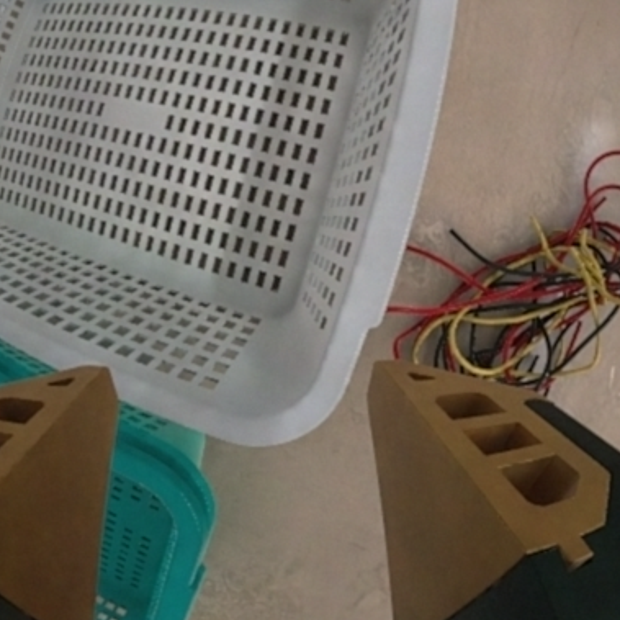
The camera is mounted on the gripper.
Query: How much distance lies between the point at 215,40 and the point at 85,586, point to point? Answer in millimetres. Don't use digits.
Result: two hundred eighty-seven millimetres
Query: Which of the green basket located at 166,584 and the point at 85,586 is at the front, depth-wise?
Result: the point at 85,586
Query: Say how far the point at 311,521 is from the green basket located at 166,584. Answer in millimetres. Don't use digits.
Result: one hundred thirty-seven millimetres
Query: How far is the point at 288,152 away from the point at 368,506? Answer in millimetres. Don't use digits.
Result: two hundred thirty-nine millimetres
Query: Tell me if the point at 215,40 is nearer to the camera than 200 millimetres.
Result: no
Query: Which of the point at 368,506 and the point at 48,378 is at the greater distance from the camera?
Result: the point at 368,506
